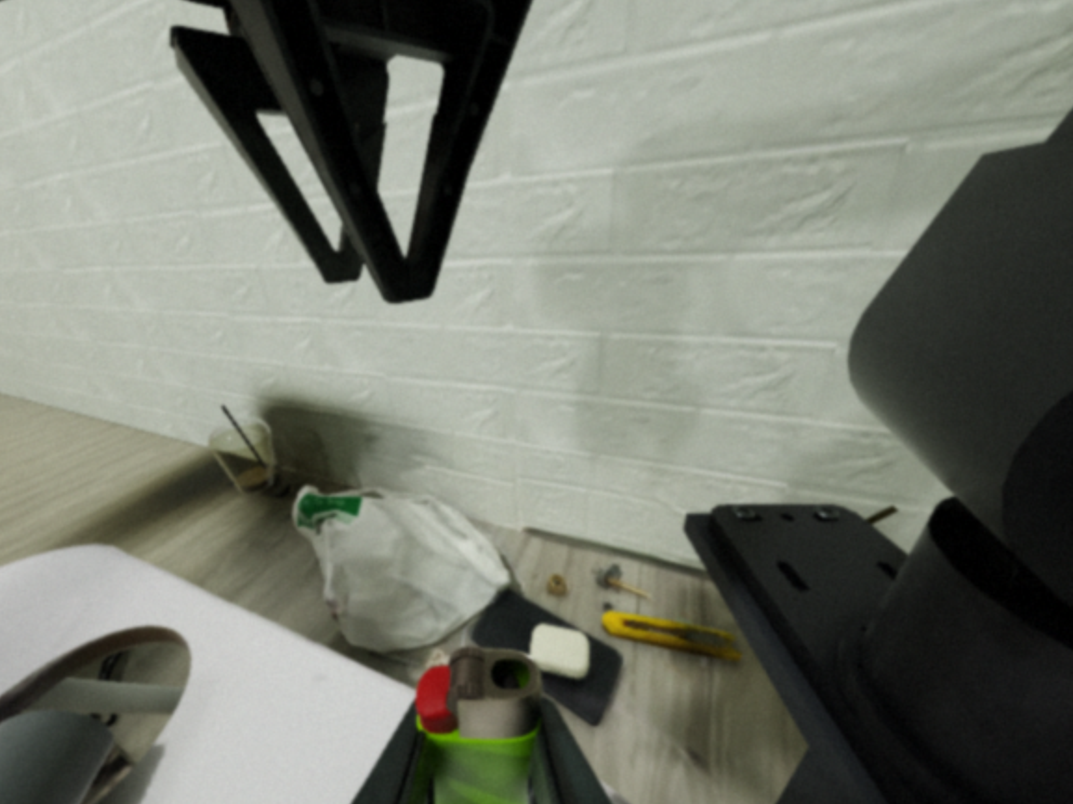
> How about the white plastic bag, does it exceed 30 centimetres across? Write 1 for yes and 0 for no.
0
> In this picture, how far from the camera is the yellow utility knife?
41.8 centimetres.
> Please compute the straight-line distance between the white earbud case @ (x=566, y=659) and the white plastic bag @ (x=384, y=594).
20.1 centimetres.
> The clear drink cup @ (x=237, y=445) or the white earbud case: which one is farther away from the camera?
The clear drink cup.
